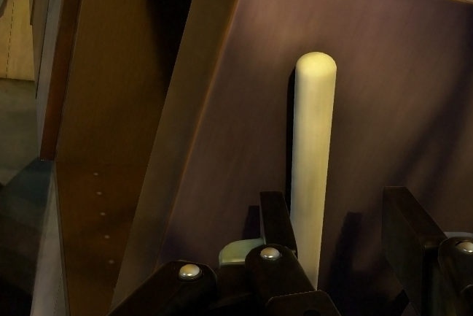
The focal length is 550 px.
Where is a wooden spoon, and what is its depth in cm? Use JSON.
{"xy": [309, 122], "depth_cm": 15.6}
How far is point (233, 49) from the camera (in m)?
0.149
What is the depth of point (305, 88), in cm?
15.0
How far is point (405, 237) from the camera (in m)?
0.146
